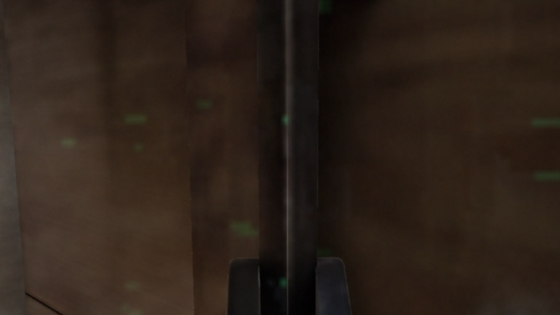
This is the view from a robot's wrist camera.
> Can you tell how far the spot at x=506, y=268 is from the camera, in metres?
0.123
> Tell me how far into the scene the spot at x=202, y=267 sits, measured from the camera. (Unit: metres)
0.201
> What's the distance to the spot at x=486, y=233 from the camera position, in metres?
0.126
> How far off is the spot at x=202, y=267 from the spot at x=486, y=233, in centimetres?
10.6
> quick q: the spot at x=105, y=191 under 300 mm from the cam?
Nope.
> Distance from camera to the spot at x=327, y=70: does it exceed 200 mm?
Nope.
